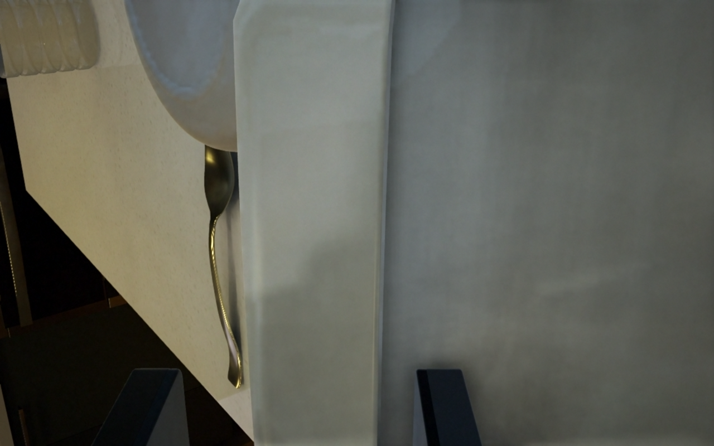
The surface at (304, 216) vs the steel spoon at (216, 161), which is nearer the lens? The surface at (304, 216)
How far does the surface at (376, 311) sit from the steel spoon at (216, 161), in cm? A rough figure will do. Around 39 cm
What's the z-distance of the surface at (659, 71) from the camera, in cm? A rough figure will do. Around 9 cm
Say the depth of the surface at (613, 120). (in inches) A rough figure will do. Around 4 in
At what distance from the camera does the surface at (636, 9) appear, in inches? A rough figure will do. Around 3 in
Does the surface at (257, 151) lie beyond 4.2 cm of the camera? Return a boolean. True
